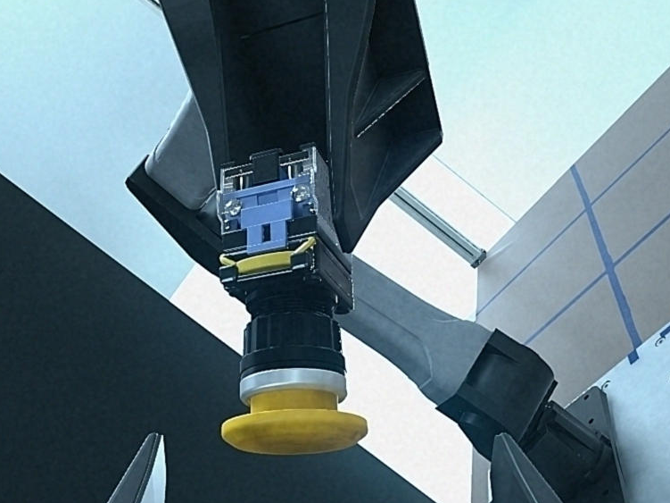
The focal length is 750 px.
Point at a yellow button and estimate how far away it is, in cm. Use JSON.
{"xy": [285, 364], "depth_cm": 18.7}
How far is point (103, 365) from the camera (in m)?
1.358
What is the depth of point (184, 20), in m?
0.236
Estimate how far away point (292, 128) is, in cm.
27.5
